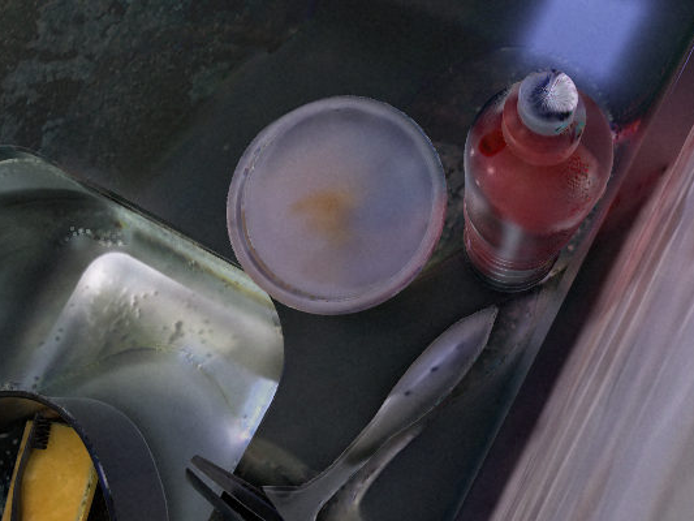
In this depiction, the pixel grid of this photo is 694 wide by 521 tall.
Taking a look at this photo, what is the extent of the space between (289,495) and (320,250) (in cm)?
14.8

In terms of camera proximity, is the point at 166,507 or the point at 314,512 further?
the point at 166,507

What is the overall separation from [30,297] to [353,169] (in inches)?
16.44

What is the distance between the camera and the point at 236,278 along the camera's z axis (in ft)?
1.862

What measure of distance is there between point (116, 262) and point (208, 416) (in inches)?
6.94

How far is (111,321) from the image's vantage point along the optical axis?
23.95 inches

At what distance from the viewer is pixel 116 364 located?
0.600m

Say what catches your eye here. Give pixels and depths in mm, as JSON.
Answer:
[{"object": "grey utensil", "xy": [457, 352], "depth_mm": 364}, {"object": "red bottle", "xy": [509, 219], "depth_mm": 233}, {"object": "black cleaning brush", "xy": [31, 443], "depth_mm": 565}]

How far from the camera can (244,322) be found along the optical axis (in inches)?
22.79

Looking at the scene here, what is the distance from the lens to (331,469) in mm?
366

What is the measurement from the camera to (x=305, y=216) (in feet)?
1.132

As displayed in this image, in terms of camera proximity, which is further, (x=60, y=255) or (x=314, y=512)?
(x=60, y=255)

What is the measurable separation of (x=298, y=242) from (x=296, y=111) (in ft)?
0.244

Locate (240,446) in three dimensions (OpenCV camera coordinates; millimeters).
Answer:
(-94, 164, 559)

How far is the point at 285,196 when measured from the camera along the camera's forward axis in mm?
350

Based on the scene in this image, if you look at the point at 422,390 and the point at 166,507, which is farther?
the point at 166,507

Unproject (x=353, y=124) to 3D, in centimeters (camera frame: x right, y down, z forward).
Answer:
(0.4, -7.5, 34.7)

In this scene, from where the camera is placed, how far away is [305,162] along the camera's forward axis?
0.350 meters
